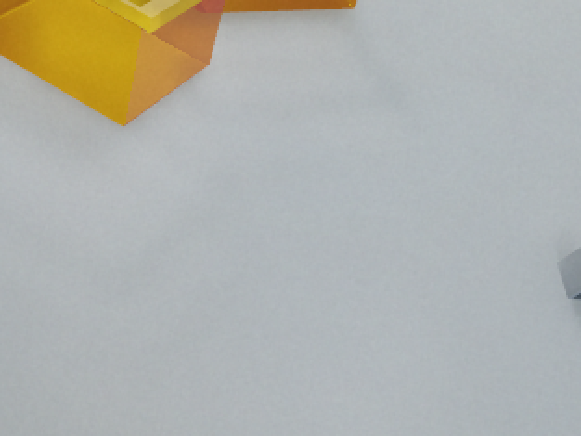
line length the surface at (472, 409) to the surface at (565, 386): 8.6 centimetres
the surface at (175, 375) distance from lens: 65.7 centimetres
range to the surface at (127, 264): 71.7 centimetres
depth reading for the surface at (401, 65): 99.0 centimetres
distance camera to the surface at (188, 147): 82.4 centimetres
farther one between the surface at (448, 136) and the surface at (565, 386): the surface at (448, 136)
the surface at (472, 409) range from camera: 69.2 centimetres
